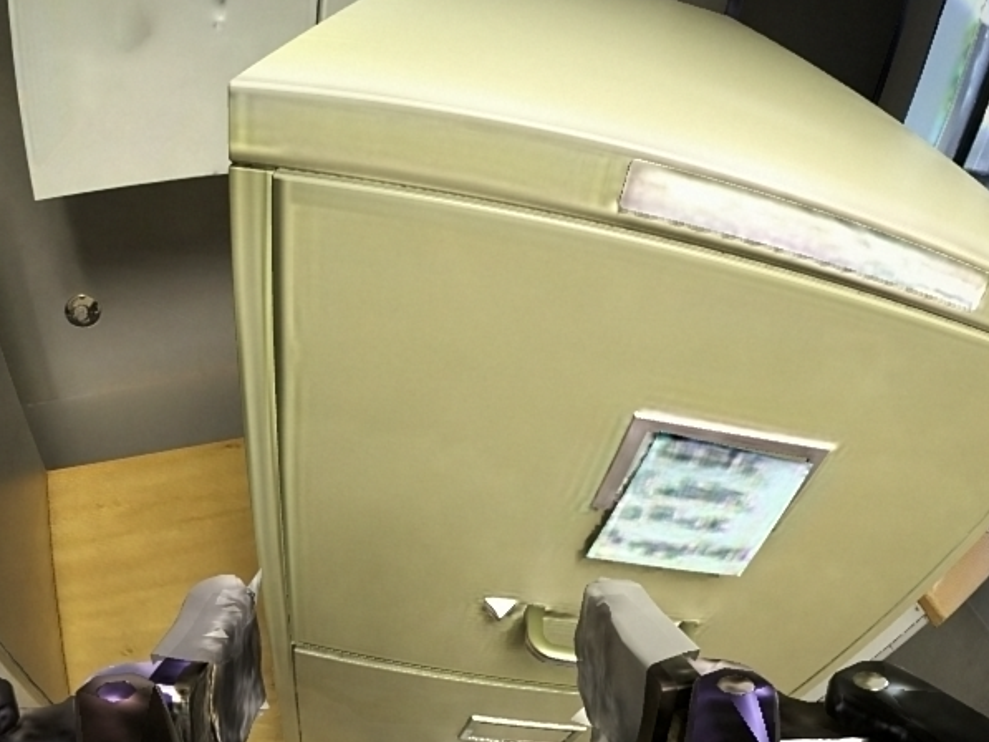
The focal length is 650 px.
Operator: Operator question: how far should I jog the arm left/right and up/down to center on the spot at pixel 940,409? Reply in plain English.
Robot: In the wrist camera view, aligning the jaws with the spot at pixel 940,409 takes a move of 8.3 in to the right and 1.3 in up.
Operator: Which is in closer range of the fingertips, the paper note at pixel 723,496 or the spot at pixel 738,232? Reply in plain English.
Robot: Of the spot at pixel 738,232 and the paper note, the fingertips are closer to the spot at pixel 738,232.
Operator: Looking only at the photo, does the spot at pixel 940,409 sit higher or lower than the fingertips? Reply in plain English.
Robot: The spot at pixel 940,409 is higher in the photo.
